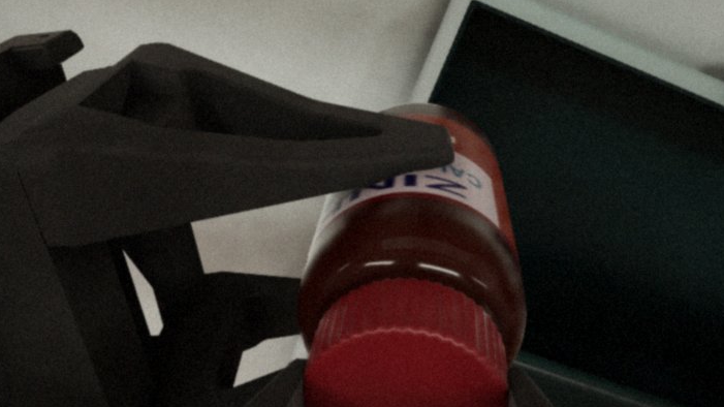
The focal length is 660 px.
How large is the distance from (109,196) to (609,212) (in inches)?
9.28

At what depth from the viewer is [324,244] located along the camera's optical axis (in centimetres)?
12.3

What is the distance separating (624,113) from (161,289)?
197mm

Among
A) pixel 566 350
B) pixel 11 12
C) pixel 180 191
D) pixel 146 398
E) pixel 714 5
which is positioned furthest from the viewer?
pixel 566 350

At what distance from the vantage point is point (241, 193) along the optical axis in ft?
0.402

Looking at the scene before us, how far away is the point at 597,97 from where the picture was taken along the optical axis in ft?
0.880

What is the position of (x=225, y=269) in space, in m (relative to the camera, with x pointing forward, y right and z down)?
(0.332, -0.069, 0.033)

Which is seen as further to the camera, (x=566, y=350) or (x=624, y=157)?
(x=566, y=350)

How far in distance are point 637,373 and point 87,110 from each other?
0.280 m

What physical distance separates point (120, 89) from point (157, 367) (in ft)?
0.224

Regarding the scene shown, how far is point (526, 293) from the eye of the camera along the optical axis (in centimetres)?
31.7

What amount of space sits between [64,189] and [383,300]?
57 millimetres

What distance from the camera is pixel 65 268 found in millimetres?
122

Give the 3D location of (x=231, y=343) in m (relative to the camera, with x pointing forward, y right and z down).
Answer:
(0.169, -0.033, 0.036)

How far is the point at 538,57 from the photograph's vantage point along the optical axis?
263mm

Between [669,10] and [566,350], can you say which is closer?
[669,10]

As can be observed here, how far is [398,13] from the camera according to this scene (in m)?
0.264

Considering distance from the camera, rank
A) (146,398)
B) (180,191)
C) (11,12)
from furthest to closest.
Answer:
(11,12) > (146,398) > (180,191)

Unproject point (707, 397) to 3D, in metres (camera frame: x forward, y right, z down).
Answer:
(0.314, 0.167, 0.093)

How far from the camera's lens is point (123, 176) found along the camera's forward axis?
0.374 feet

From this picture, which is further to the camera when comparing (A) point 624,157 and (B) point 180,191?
(A) point 624,157

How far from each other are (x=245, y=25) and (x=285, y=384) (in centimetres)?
20.2

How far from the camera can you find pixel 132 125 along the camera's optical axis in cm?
12.0
